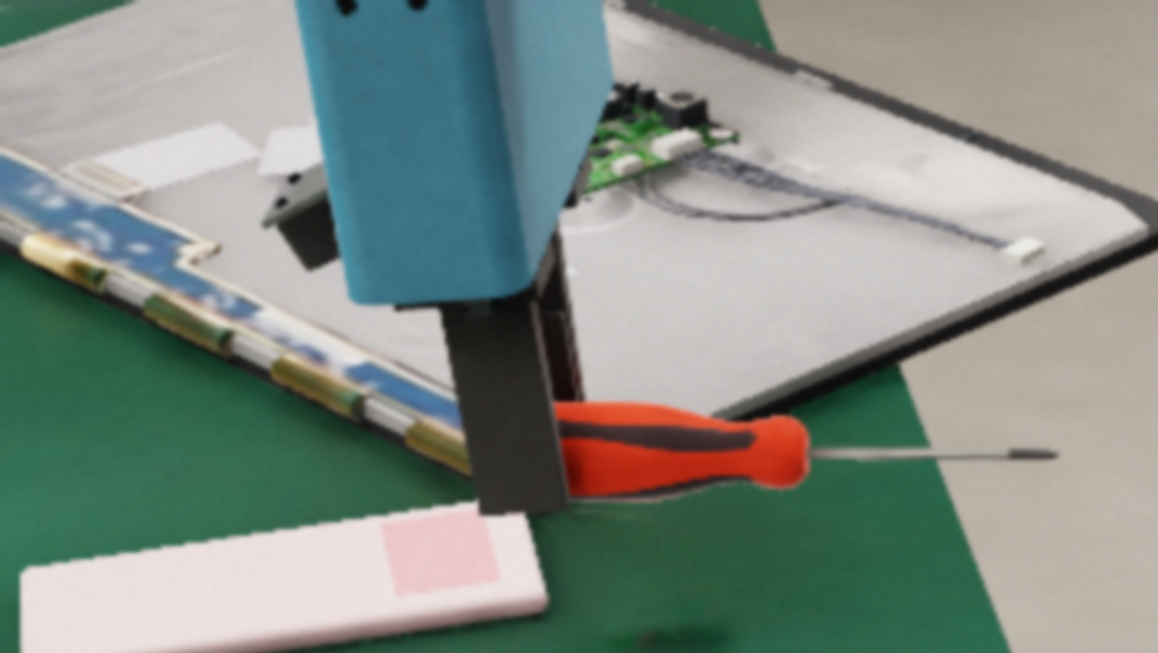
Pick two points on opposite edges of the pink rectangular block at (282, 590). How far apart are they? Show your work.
True size ≈ 15.0 cm
Edge pixels: (20, 629), (534, 553)
Size in the image = sqrt((534 - 20)^2 + (629 - 553)^2) = 520 px
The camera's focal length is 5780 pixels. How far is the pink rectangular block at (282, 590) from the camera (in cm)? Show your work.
Distance = focal length * true size / size in the image = 5780 * 15.0 / 520 = 166.7 cm
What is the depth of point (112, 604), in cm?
165.9
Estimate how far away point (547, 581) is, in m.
1.681
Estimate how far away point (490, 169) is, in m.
1.396
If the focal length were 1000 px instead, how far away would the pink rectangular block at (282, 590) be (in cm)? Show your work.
Distance = focal length * true size / size in the image = 1000 * 15.0 / 520 = 28.8 cm
